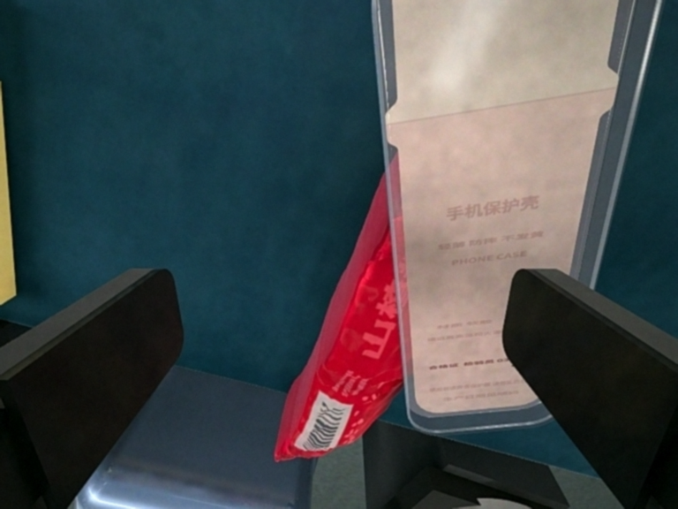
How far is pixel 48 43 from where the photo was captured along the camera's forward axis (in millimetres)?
144

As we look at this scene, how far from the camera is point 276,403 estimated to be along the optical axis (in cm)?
38.3

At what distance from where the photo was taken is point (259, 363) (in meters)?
0.229

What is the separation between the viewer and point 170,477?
0.284 metres

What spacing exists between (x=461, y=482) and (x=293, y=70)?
33.7cm

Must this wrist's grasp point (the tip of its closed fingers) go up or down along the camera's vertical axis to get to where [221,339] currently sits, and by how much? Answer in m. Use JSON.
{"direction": "down", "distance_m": 0.045}

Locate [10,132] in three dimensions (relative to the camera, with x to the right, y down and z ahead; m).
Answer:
(-0.161, -0.060, 0.161)

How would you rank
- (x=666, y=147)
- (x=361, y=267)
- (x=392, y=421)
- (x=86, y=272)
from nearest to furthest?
1. (x=361, y=267)
2. (x=666, y=147)
3. (x=86, y=272)
4. (x=392, y=421)

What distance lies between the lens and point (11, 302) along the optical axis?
207 millimetres

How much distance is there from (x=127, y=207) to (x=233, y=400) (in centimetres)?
26.6

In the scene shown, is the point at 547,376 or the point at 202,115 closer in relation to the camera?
the point at 547,376

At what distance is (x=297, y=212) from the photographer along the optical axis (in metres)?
0.178

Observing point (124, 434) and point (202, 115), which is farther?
point (124, 434)

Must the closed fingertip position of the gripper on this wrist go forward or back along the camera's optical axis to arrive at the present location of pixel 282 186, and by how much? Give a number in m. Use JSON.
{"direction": "forward", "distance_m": 0.094}

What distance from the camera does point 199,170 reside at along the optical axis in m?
0.169

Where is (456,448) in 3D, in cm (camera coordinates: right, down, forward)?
(10.8, 17.8, 30.2)

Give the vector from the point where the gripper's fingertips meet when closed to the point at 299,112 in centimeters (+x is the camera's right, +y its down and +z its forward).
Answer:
(-1.9, -7.8, 7.8)

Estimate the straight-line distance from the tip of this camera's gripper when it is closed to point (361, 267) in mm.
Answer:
61

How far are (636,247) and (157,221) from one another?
10.57 inches

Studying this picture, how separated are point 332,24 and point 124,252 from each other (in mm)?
163

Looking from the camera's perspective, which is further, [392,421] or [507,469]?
[507,469]

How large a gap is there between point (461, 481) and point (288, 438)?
0.188 metres

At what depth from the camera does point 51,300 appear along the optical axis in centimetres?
20.6

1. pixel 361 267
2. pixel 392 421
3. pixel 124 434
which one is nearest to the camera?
pixel 361 267

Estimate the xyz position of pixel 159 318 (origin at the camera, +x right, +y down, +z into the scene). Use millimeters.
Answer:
(-37, 13, 67)

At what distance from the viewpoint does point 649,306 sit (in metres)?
0.204

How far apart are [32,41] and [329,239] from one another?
15.9 centimetres
